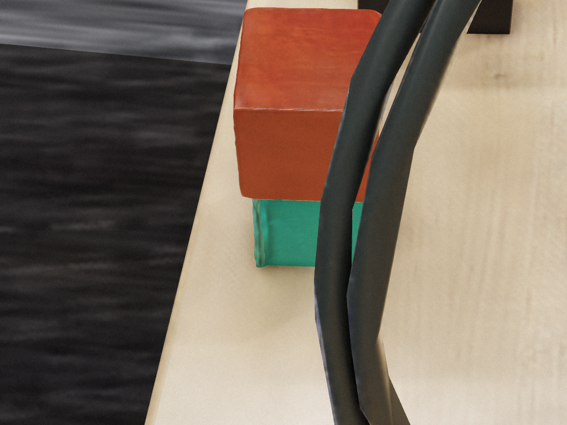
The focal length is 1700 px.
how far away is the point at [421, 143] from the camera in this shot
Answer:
approx. 694 millimetres
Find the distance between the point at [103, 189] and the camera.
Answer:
approx. 1966 millimetres
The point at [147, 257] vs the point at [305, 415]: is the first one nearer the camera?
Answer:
nope
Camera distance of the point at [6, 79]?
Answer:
approx. 2076 millimetres
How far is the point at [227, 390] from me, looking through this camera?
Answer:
approx. 624 millimetres
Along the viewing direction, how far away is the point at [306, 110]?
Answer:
approx. 581 millimetres
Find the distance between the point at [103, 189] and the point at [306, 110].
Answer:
approx. 1401 millimetres
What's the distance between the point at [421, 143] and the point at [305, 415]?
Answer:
approx. 137 millimetres
